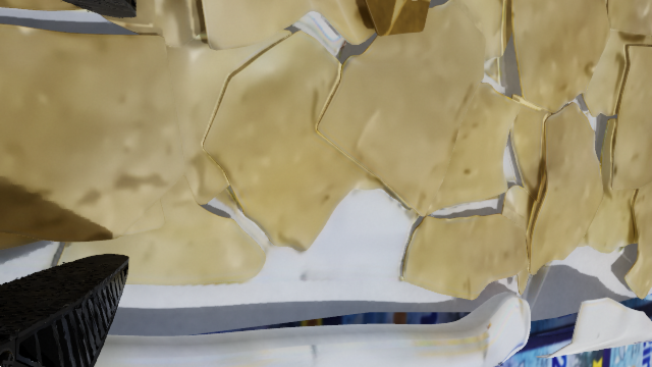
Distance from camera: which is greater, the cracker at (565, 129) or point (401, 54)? cracker at (565, 129)
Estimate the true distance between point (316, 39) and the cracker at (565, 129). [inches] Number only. 7.2
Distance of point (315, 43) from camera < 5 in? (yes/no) no
